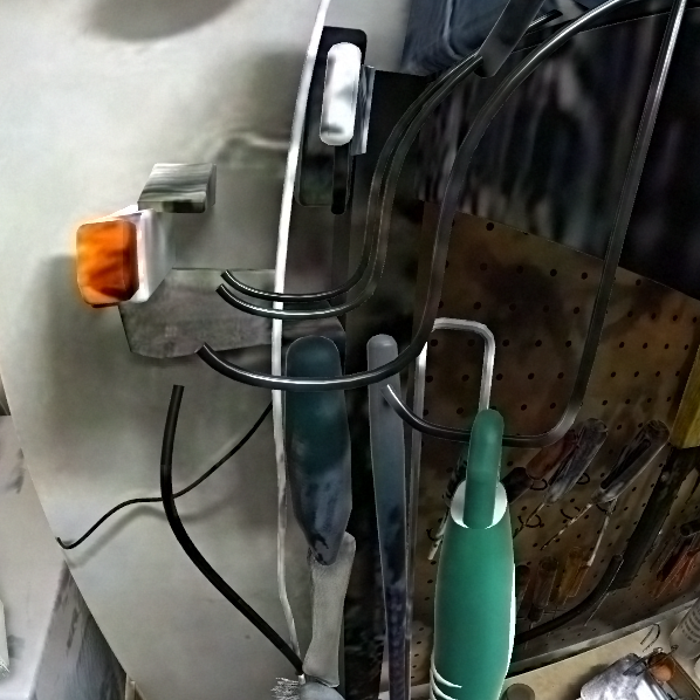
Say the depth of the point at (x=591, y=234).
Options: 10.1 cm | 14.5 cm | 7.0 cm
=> 10.1 cm
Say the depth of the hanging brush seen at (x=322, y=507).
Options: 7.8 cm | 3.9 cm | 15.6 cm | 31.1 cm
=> 15.6 cm
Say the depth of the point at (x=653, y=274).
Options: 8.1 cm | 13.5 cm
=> 8.1 cm
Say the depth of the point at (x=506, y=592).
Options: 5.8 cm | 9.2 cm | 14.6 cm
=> 9.2 cm
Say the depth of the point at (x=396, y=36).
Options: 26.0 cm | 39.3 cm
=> 26.0 cm
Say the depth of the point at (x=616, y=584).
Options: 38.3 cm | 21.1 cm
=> 38.3 cm
